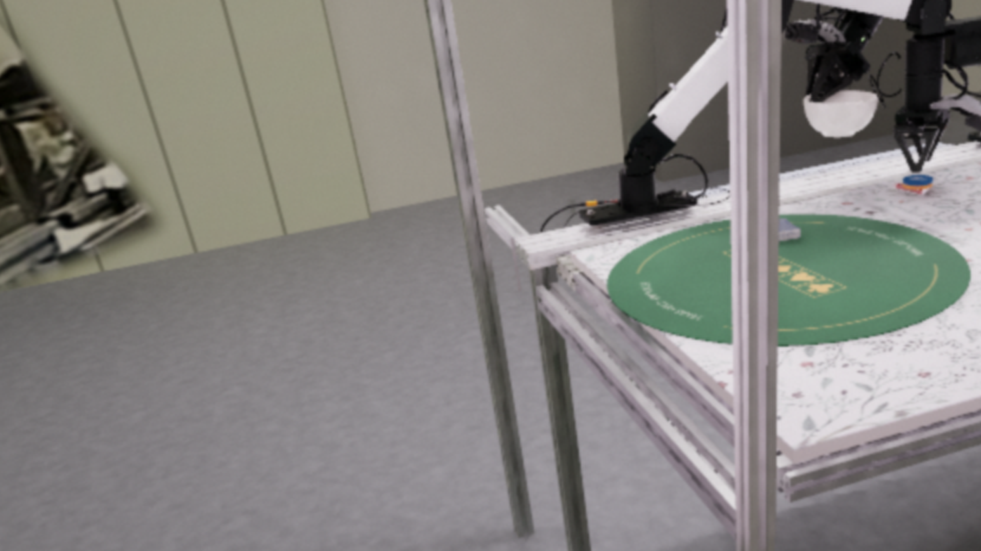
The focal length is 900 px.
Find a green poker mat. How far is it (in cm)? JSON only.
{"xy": [839, 297], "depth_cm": 118.4}
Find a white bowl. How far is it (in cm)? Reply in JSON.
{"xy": [855, 116], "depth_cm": 146.2}
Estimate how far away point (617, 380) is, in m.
1.192
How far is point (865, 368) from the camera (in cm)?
101.3
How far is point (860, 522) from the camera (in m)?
1.982
